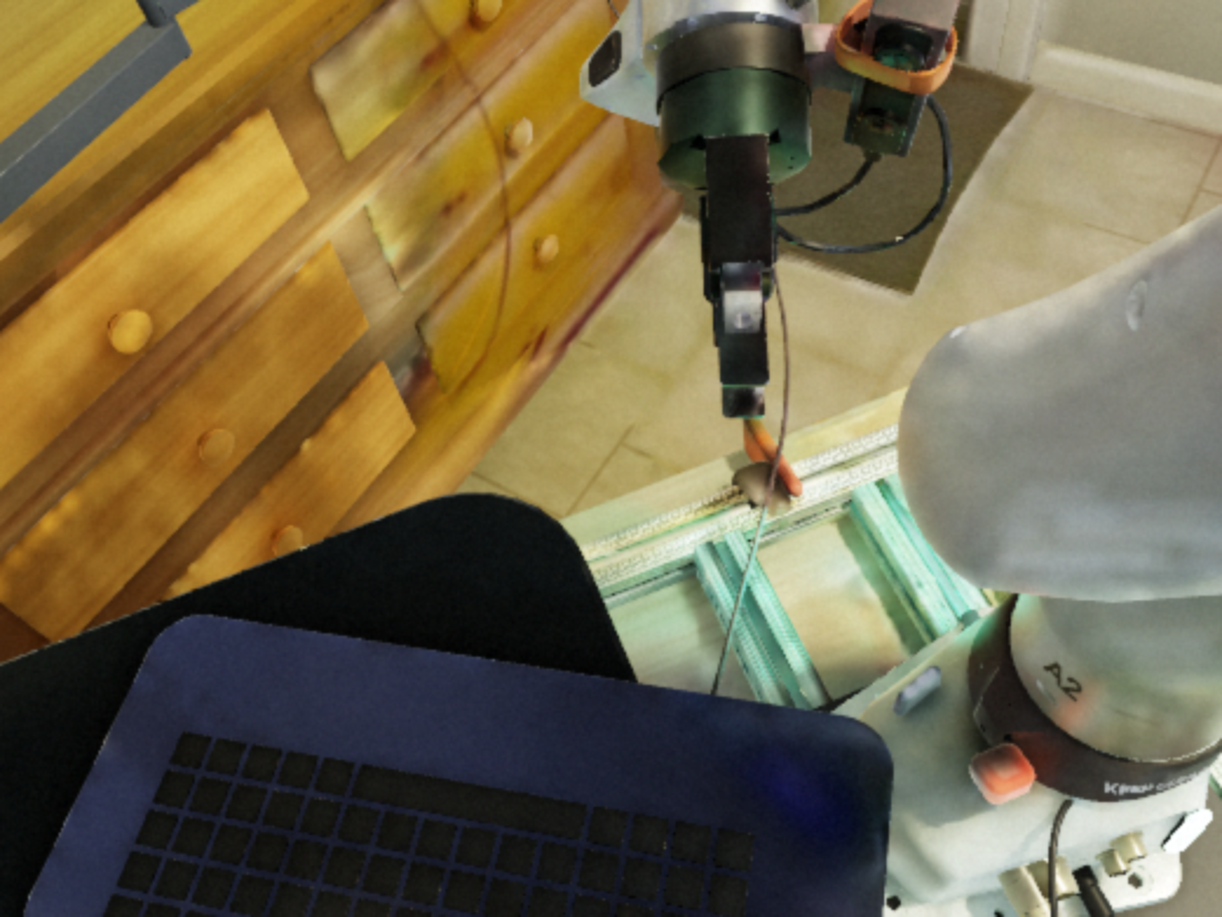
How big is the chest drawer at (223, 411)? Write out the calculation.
True size ≈ 50.3 cm
Edge pixels: (18, 616), (349, 286)
Apparent size = sqrt((349 - 18)^2 + (616 - 286)^2) = 467 px
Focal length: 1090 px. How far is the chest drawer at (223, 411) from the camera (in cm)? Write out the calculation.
Depth = focal length * true size / apparent size = 1090 * 50.3 / 467 = 117.4 cm
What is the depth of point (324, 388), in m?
1.378
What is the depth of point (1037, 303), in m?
0.371
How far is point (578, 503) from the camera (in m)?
1.700
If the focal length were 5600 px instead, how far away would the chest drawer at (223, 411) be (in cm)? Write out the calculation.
Depth = focal length * true size / apparent size = 5600 * 50.3 / 467 = 603.2 cm
